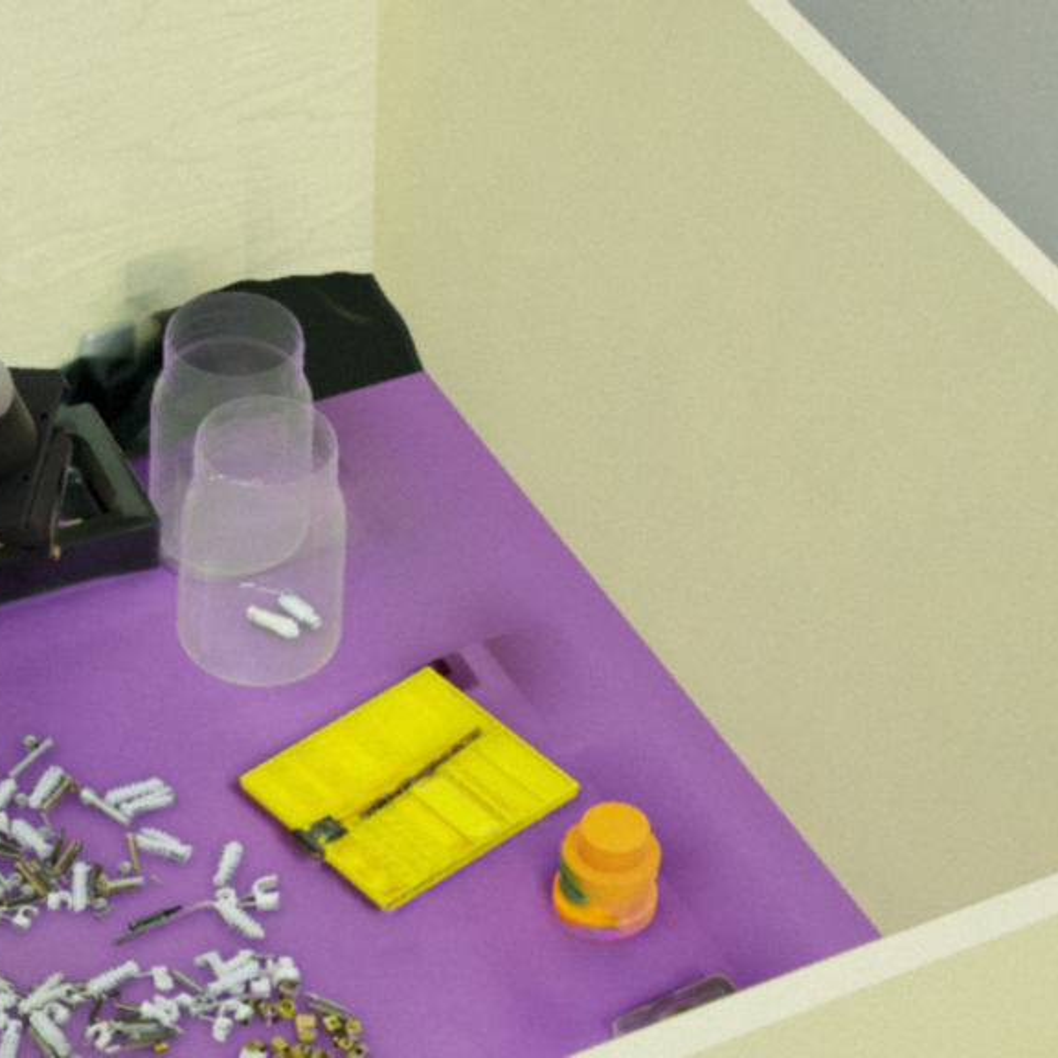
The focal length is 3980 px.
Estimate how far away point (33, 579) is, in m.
2.250
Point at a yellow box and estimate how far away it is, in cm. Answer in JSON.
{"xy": [463, 772], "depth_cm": 216.1}
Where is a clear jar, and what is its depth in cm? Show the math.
Location: (254, 636)
Opposite edges: (256, 686), (269, 395)
Size in pixels = sqrt((269 - 256)^2 + (686 - 395)^2) = 291 px
Real size ≈ 16.3 cm
Depth = focal length * real size / size in pixels = 3980 * 16.3 / 291 = 222.9 cm
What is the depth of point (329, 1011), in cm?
203.5
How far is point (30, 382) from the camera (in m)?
2.130
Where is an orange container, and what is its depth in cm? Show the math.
Location: (605, 849)
Opposite edges: (601, 940), (612, 802)
Size in pixels = sqrt((612 - 601)^2 + (940 - 802)^2) = 138 px
Real size ≈ 7.3 cm
Depth = focal length * real size / size in pixels = 3980 * 7.3 / 138 = 210.5 cm
